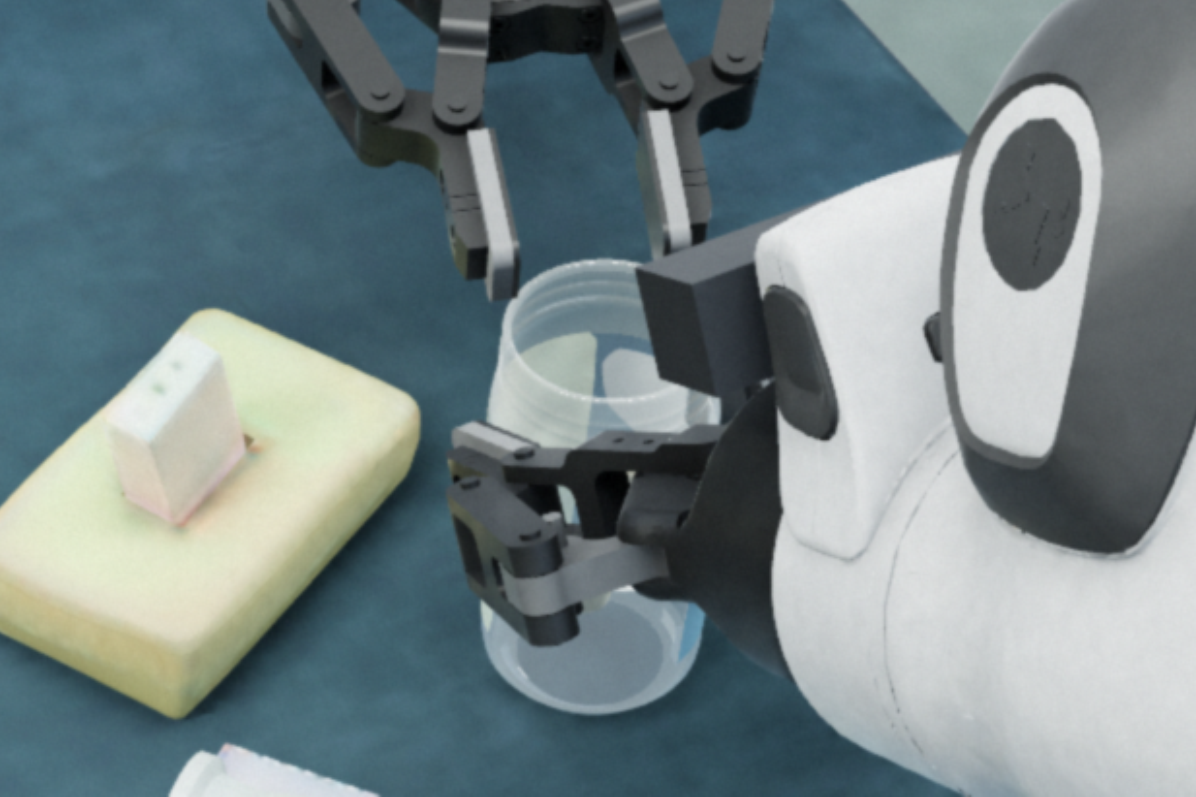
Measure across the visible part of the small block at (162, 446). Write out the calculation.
Physical span ~ 3.9 cm
Opposite edges: (123, 488), (227, 380)
Apparent span = sqrt((227 - 123)**2 + (488 - 380)**2) = 150 px
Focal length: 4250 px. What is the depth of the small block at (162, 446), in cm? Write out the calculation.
Distance = focal length * physical span / apparent span = 4250 * 3.9 / 150 = 110.5 cm
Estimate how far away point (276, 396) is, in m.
1.13
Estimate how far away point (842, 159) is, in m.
1.25
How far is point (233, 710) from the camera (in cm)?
108.6
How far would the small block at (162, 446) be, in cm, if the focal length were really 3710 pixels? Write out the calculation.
Distance = focal length * physical span / apparent span = 3710 * 3.9 / 150 = 96.5 cm
